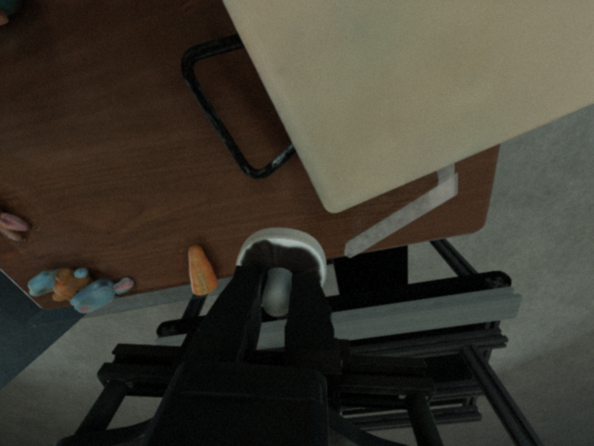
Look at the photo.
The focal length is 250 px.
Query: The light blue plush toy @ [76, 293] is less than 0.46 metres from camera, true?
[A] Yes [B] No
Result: A
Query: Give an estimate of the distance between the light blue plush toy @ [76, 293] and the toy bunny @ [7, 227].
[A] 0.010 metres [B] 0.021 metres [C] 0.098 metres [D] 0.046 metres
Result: C
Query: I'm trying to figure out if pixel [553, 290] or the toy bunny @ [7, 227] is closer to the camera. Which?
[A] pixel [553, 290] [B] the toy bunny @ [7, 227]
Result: B
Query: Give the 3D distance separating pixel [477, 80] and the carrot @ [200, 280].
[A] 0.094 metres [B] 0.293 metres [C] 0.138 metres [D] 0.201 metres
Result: B
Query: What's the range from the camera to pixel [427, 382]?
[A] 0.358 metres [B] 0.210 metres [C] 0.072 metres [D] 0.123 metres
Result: C
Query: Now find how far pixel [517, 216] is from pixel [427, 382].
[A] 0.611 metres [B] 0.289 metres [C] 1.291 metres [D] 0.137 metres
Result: C
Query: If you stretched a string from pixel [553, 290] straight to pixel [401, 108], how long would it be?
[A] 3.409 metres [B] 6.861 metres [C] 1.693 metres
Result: C
